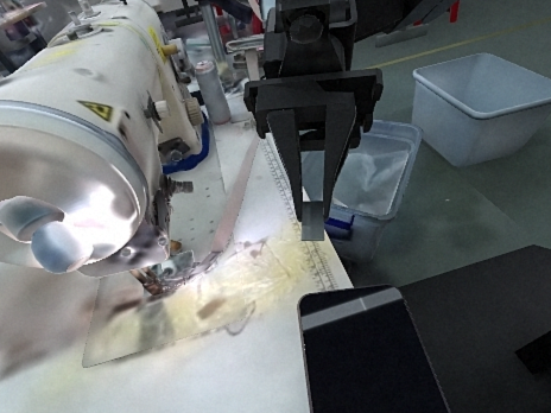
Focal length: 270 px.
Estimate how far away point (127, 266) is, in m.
0.255
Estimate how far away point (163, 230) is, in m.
0.237
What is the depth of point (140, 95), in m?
0.247
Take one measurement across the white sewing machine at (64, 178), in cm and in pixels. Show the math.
True size: about 28.2 cm
Opposite edges: (28, 61), (120, 357)
Size in pixels = sqrt((120 - 28)^2 + (357 - 61)^2) = 310 px
